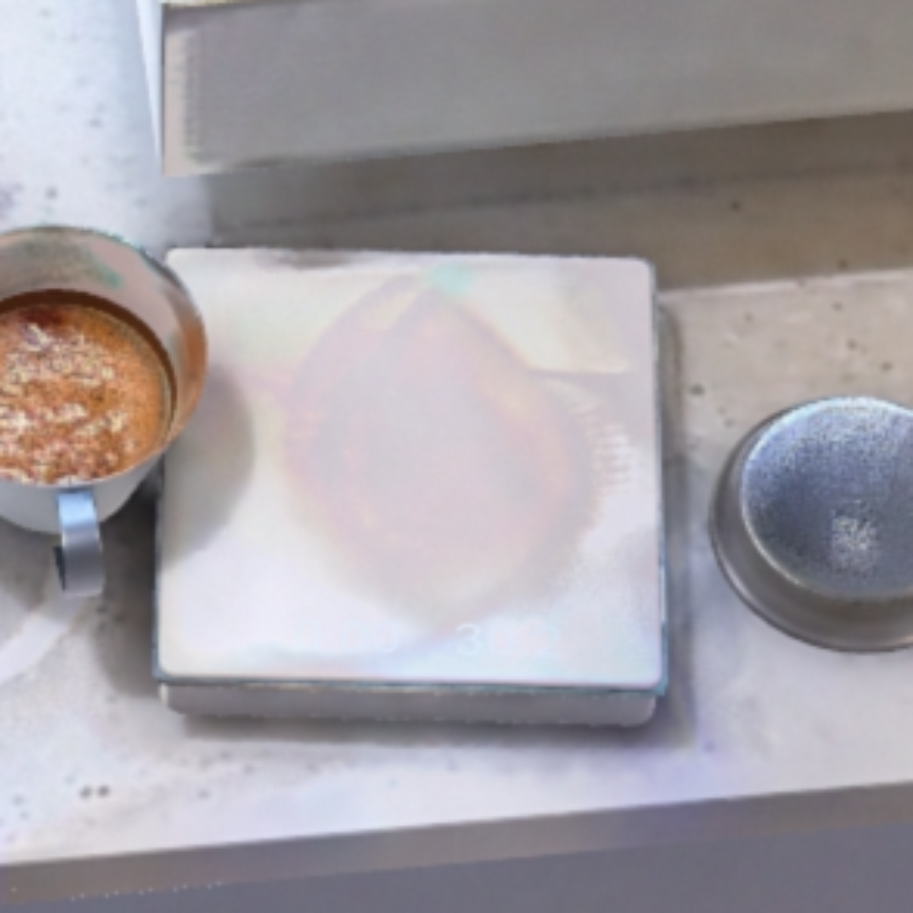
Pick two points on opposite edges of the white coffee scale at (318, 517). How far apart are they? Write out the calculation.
Physical span ≈ 12.0 cm
Edges: (158, 479), (660, 491)
Apparent span = √((660 - 158)² + (491 - 479)²) = 502 px
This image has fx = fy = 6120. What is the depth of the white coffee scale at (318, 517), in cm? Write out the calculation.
Distance from the camera = focal length · physical span / apparent span = 6120 · 12.0 / 502 = 146.3 cm
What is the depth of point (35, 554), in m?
1.49
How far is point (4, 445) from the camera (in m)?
1.47
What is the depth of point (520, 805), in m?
1.45
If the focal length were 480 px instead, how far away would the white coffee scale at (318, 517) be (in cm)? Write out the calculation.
Distance from the camera = focal length · physical span / apparent span = 480 · 12.0 / 502 = 11.5 cm
